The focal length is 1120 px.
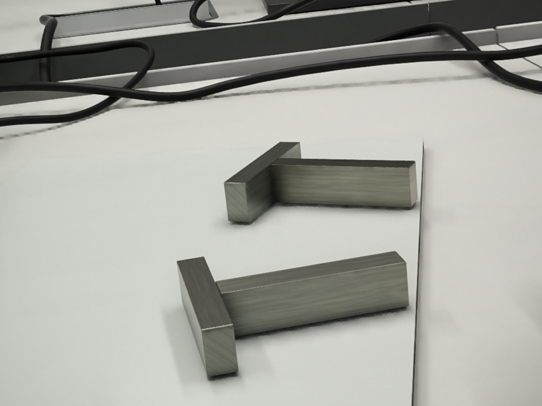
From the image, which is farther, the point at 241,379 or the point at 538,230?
the point at 538,230

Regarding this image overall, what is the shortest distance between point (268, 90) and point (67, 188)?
219mm

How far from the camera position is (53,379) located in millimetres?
333

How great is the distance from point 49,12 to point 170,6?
196 millimetres

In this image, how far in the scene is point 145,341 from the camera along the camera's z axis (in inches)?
13.86

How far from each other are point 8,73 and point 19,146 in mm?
289

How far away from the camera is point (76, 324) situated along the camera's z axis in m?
0.37

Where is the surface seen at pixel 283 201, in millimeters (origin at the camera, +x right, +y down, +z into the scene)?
(5, -1, 468)

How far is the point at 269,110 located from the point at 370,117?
0.227 ft

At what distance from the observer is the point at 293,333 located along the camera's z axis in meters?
0.35

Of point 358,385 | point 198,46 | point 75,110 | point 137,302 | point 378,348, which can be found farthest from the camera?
point 198,46

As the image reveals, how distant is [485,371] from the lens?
0.32 metres

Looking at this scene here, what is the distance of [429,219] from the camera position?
45.1 cm

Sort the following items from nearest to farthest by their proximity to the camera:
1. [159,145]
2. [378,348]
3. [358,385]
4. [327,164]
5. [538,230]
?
[358,385], [378,348], [538,230], [327,164], [159,145]

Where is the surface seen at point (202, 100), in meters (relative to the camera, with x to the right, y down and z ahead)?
(-0.043, -0.064, 0.702)

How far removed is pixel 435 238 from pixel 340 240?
0.04m

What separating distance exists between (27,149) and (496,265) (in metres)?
0.32

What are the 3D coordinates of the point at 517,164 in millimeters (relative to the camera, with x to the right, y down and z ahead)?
(112, -17, 509)

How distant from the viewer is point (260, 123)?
0.63m

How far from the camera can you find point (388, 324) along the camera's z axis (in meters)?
0.35

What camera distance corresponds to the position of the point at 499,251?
411mm

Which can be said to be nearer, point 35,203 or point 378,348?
point 378,348
